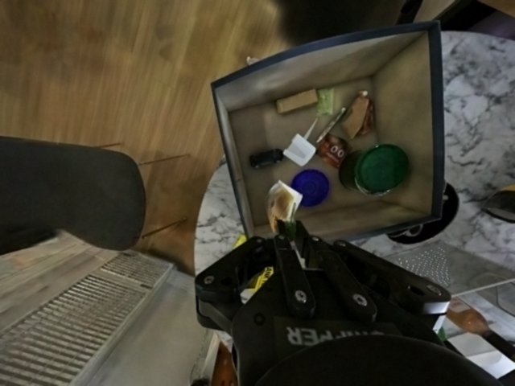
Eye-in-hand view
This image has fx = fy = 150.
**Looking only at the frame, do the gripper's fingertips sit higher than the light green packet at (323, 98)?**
no

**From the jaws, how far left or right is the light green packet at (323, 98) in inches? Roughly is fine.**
4 right

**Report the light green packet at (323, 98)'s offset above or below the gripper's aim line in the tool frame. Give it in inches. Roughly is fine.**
8 up

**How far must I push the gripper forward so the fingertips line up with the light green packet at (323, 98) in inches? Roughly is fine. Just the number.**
7

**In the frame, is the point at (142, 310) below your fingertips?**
yes

